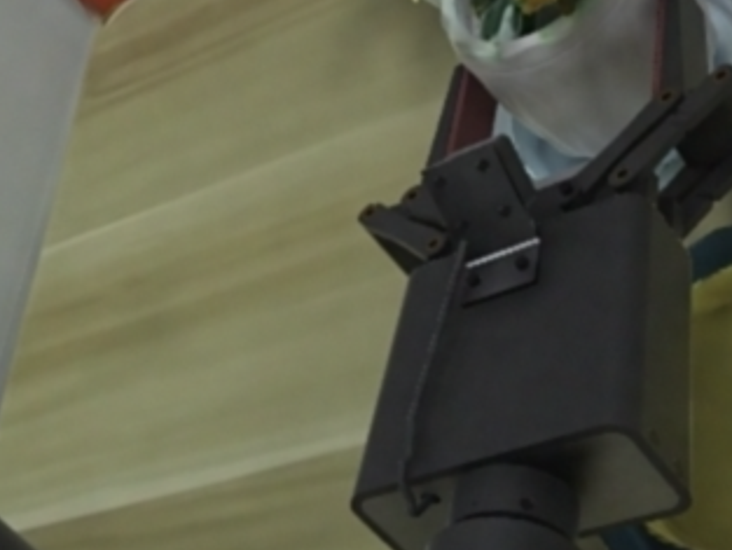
### Estimate the distance from the camera to the white pot seen at (560,55). Tell me briefly.
21 inches.

### The surface at (31,492) or the surface at (431,214), which one's closer? Tell me briefly.
The surface at (431,214) is closer.

### Checking: how far is the surface at (295,370) from my camera right now? Tell me briefly.
Around 27 inches.

### what is distance of the surface at (670,186) to the camera
Tell me briefly.
That's 20 inches.

### Check which of the surface at (426,396) and the surface at (15,10) is farther from the camera. Tell me briefly.
The surface at (15,10) is further.

### What's the depth to the surface at (443,347)? Tell me briefly.
The surface at (443,347) sits about 18 inches away.

